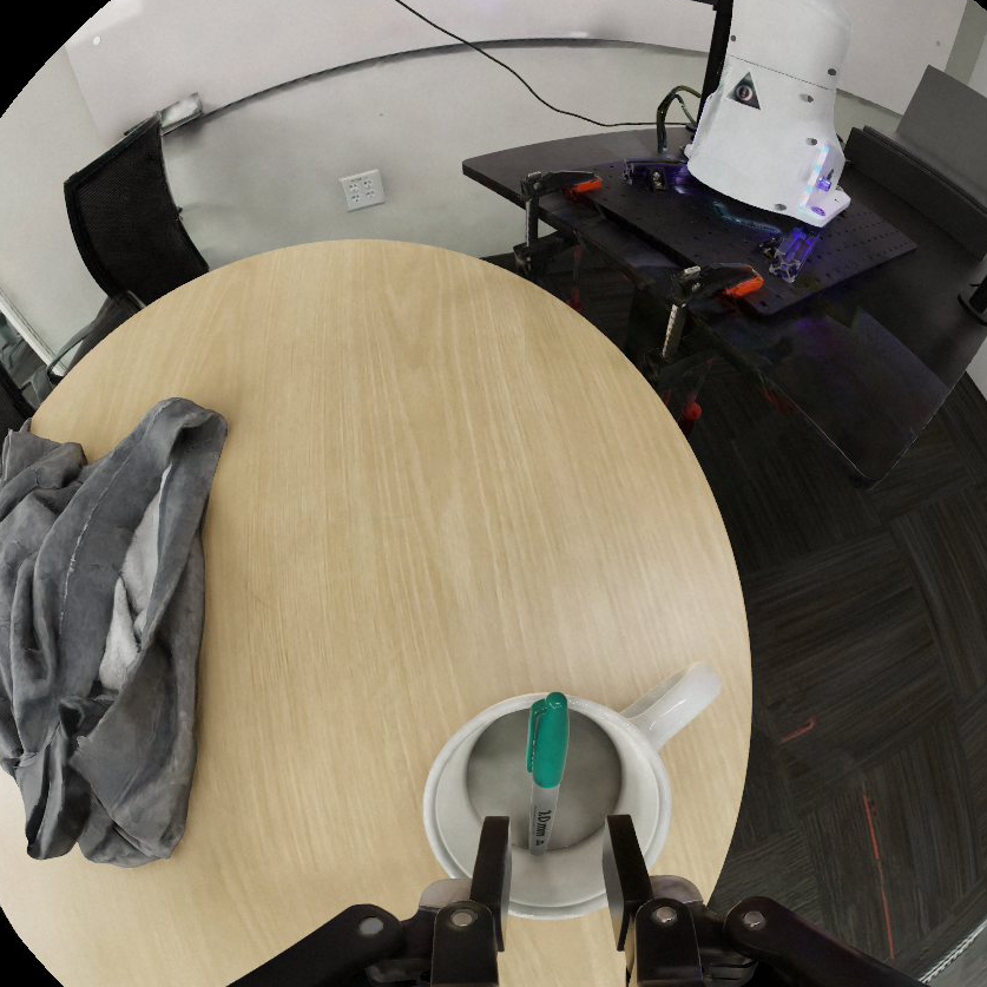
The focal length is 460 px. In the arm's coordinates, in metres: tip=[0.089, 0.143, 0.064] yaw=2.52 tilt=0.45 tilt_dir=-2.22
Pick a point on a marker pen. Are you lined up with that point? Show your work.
Marker pen: pixel (544, 810)
Where the gripper would land: (550, 804)
Gap right in the picture ≈ -0.003 m
Gap up in the picture ≈ -0.004 m
Picture right, in the arm's axes = (cos(yaw), sin(yaw)) = (cos(2.52), sin(2.52)) = (-0.813, 0.582)
Picture up, in the arm's axes = (-sin(yaw), cos(yaw)) = (-0.582, -0.813)
Move = gap right × picture right + gap up × picture up = -0.003 × (-0.813, 0.582) + (-0.004) × (-0.582, -0.813) = (0.005, 0.002) m
Goal = tip + move = (0.089, 0.143) + (0.005, 0.002) = (0.094, 0.145) m
Length of the move = √(0.005² + 0.002²) = 0.005 m
Lined up (within 0.02 m)? 0.005 < 0.02, so yes
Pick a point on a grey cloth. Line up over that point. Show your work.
Grey cloth: pixel (105, 748)
Where the gripper would land: (550, 804)
Gap right in the picture ≈ -0.267 m
Gap up in the picture ≈ -0.019 m (measured parallel to the ground, though from here the point appears above the landing spot)
Picture right, in the arm's axes = (cos(yaw), sin(yaw)) = (cos(2.52), sin(2.52)) = (-0.813, 0.582)
Picture up, in the arm's axes = (-sin(yaw), cos(yaw)) = (-0.582, -0.813)
Move = gap right × picture right + gap up × picture up = -0.267 × (-0.813, 0.582) + (-0.019) × (-0.582, -0.813) = (0.228, -0.140) m
Goal = tip + move = (0.089, 0.143) + (0.228, -0.140) = (0.317, 0.003) m
Length of the move = √(0.228² + (-0.140)²) = 0.268 m
Lined up to begin with (within 0.02 m)? 0.268 ≥ 0.02, so no
